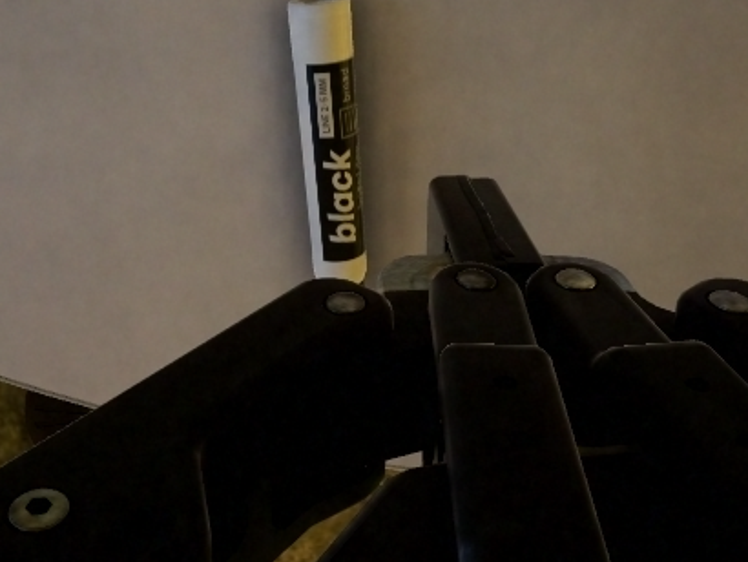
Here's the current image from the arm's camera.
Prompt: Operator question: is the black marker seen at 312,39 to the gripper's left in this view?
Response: Yes

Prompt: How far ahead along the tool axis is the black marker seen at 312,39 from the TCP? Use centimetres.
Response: 11.5

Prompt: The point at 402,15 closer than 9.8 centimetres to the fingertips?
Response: No

